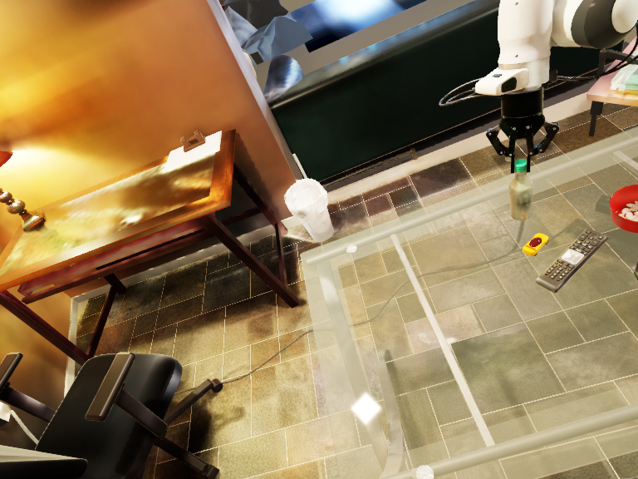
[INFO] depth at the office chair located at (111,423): 147 cm.
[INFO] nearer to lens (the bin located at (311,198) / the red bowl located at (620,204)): The red bowl.
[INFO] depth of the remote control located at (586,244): 90 cm.
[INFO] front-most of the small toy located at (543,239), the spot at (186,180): The small toy located at (543,239).
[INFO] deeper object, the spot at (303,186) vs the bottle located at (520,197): The spot at (303,186).
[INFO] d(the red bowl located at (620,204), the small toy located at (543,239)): 20 cm.
